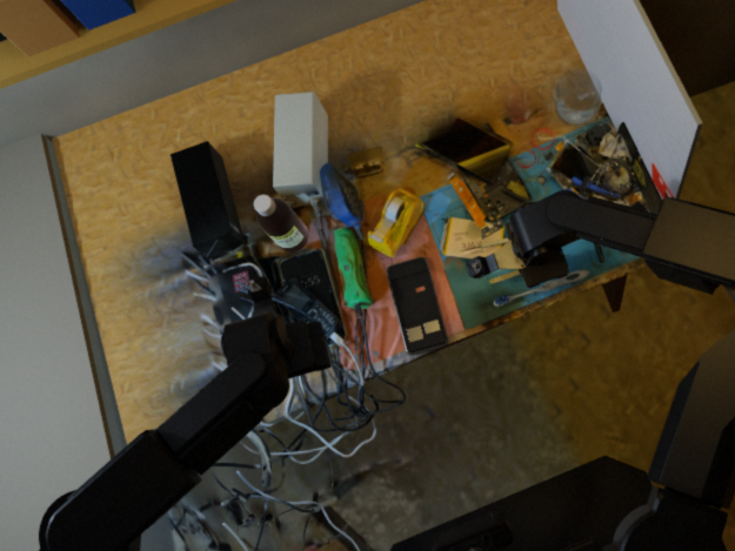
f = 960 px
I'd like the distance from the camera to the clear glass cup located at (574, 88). roughly 5.0 feet
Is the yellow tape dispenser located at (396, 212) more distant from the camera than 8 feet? no
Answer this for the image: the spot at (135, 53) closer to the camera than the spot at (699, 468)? no
